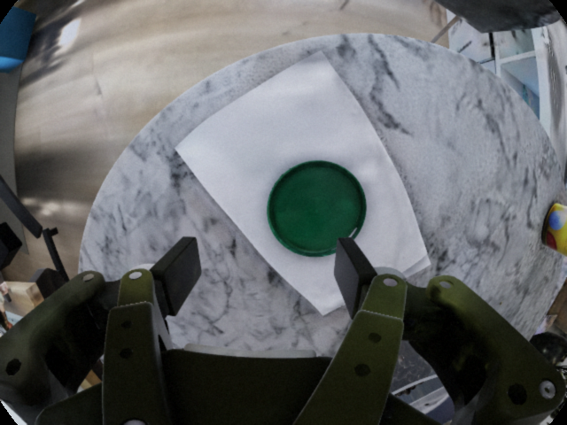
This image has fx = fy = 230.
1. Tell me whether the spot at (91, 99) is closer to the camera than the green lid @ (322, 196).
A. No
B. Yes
A. No
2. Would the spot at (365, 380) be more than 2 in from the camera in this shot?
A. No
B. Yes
A. No
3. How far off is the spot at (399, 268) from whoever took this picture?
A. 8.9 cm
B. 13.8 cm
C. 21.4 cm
C. 21.4 cm
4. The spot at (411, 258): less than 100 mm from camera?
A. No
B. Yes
A. No
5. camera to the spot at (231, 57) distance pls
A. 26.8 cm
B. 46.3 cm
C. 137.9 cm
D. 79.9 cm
D. 79.9 cm
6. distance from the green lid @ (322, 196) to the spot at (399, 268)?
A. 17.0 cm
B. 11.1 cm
B. 11.1 cm
